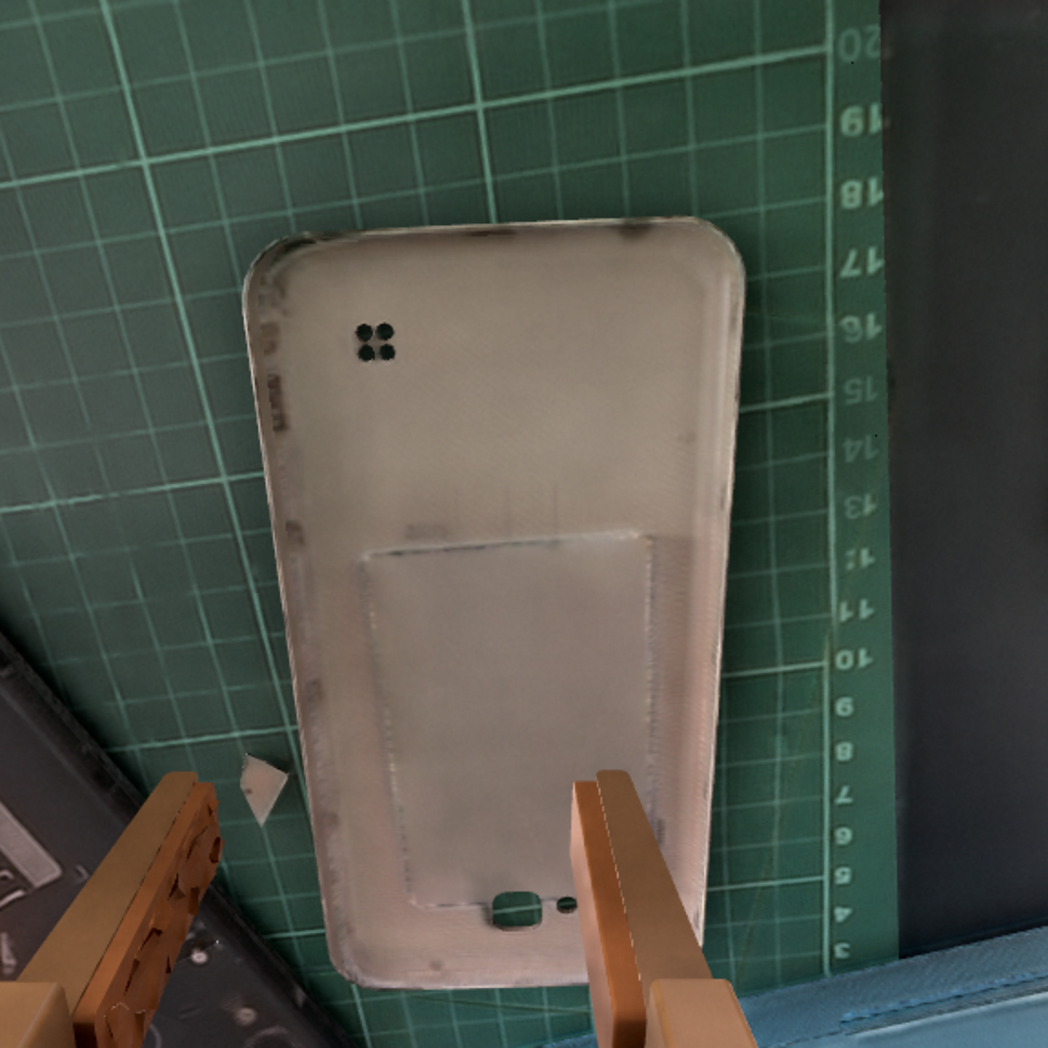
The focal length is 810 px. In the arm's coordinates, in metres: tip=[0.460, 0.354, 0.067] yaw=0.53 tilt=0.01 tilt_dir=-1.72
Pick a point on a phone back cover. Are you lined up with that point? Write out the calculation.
Phone back cover: at (448, 621)
Spot straight below the gripper: (421, 664)
Gap right in the picture ≈ 0.005 m
Gap up in the picture ≈ 0.009 m
Picture right, in the arm's axes = (cos(yaw), sin(yaw)) = (cos(0.53), sin(0.53)) = (0.863, 0.506)
Picture up, in the arm's axes = (-sin(yaw), cos(yaw)) = (-0.506, 0.863)
Move = gap right × picture right + gap up × picture up = 0.005 × (0.863, 0.506) + 0.009 × (-0.506, 0.863) = (0.000, 0.010) m
Goal = tip + move = (0.460, 0.354) + (0.000, 0.010) = (0.460, 0.364) m
Length of the move = √(0.000² + 0.010²) = 0.010 m
Lined up (within 0.02 m)? 0.010 < 0.02, so yes
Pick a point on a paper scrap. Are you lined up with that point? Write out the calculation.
Paper scrap: at (257, 779)
Spot straight below the gripper: (421, 664)
Gap right in the picture ≈ -0.031 m
Gap up in the picture ≈ -0.023 m
Picture right, in the arm's axes = (cos(yaw), sin(yaw)) = (cos(0.53), sin(0.53)) = (0.863, 0.506)
Picture up, in the arm's axes = (-sin(yaw), cos(yaw)) = (-0.506, 0.863)
Move = gap right × picture right + gap up × picture up = -0.031 × (0.863, 0.506) + (-0.023) × (-0.506, 0.863) = (-0.015, -0.036) m
Goal = tip + move = (0.460, 0.354) + (-0.015, -0.036) = (0.445, 0.318) m
Length of the move = √((-0.015)² + (-0.036)²) = 0.039 m
Lined up (within 0.02 m)? 0.039 ≥ 0.02, so no
